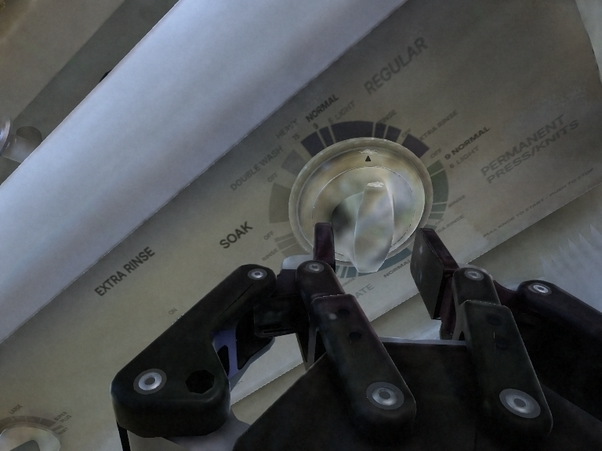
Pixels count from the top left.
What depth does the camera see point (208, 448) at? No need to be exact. 8 centimetres
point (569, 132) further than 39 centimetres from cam no
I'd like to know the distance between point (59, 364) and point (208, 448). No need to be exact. 22 centimetres
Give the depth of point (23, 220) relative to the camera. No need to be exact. 21 centimetres
